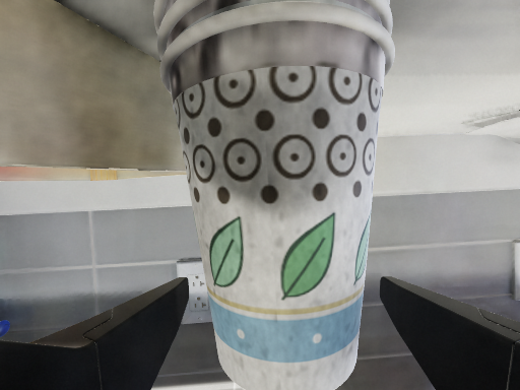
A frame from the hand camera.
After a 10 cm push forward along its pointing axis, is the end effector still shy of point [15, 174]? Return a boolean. False
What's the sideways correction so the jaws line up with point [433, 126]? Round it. Right by 24 cm.
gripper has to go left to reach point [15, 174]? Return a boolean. True
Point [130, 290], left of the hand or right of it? Left.
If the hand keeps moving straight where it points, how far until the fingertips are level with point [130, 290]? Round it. 28 cm.
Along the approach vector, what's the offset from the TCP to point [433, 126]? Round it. 26 cm.
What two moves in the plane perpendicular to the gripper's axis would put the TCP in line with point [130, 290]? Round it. Left by 25 cm; down by 17 cm.
